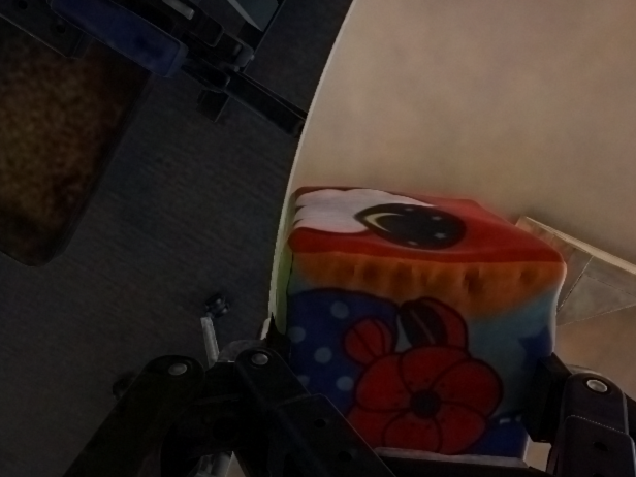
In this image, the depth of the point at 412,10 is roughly 223 mm.
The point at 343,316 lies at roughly 128 mm from the camera.
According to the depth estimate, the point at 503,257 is 126 mm from the camera.
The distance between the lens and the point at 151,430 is 91 mm.
